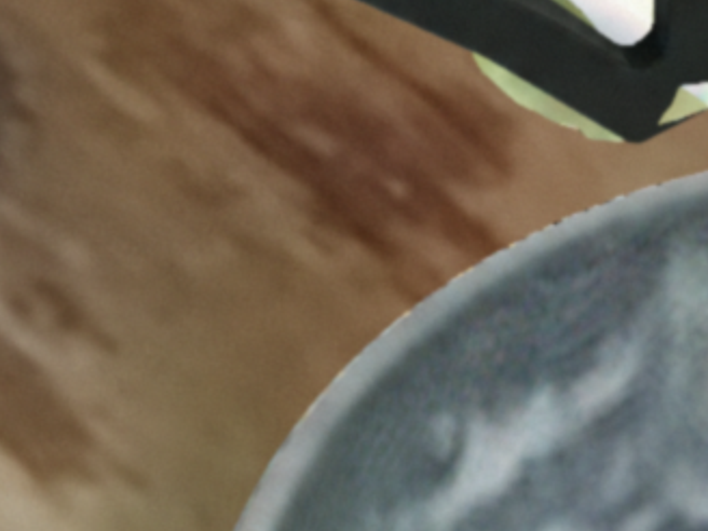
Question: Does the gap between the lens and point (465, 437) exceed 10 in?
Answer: yes

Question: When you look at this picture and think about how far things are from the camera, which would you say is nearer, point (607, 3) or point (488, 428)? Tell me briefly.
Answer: Should be point (607, 3).

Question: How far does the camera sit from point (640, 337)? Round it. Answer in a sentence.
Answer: The depth is 26 in.

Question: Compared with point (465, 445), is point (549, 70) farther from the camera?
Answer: no

